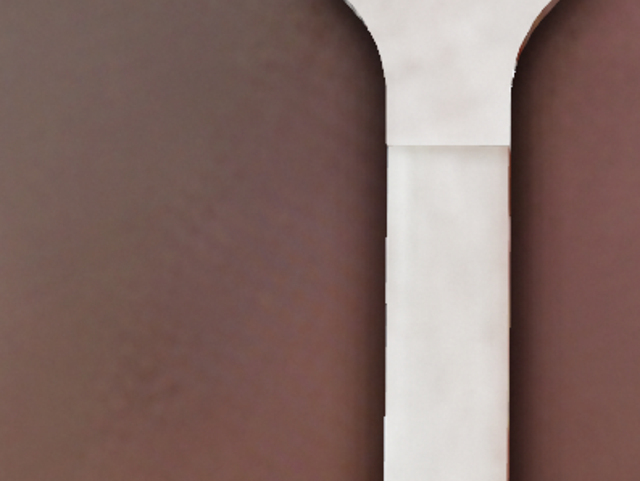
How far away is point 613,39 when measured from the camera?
138 mm

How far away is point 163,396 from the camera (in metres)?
0.14

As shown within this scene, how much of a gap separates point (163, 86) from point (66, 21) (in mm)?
12

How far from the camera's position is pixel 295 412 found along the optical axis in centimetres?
14.1

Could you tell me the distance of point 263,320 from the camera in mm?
142

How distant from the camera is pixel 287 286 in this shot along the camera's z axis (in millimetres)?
141

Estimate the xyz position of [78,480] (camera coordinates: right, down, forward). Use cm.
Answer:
(-2.4, 2.4, 14.4)

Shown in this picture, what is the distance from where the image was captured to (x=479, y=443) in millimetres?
133

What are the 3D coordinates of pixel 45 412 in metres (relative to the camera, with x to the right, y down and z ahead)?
(-0.027, 0.017, 0.144)

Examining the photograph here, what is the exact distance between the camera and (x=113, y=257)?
5.67 inches

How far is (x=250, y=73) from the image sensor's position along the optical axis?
0.14 m

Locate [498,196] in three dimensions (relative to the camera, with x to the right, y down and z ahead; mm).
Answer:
(18, -4, 133)

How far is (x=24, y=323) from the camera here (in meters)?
0.14
